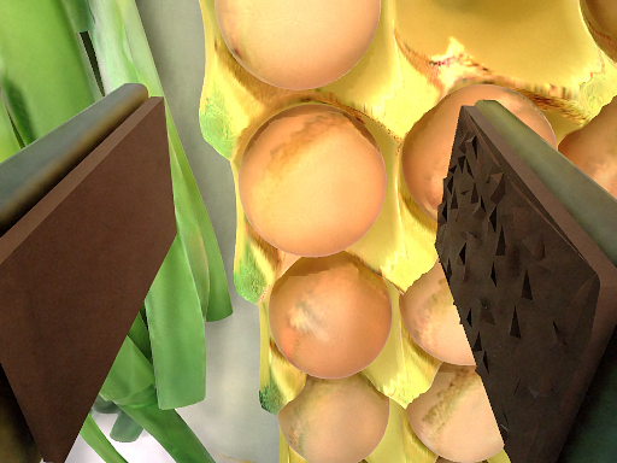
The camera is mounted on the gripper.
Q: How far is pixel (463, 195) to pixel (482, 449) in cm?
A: Approximately 14.5 cm
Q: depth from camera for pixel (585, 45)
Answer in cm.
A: Approximately 13.3 cm
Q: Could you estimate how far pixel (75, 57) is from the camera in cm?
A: Approximately 15.2 cm
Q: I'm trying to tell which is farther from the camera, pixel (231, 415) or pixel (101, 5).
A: Pixel (231, 415)
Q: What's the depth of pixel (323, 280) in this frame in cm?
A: Approximately 17.0 cm
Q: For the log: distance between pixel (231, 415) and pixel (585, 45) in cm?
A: Approximately 24.3 cm
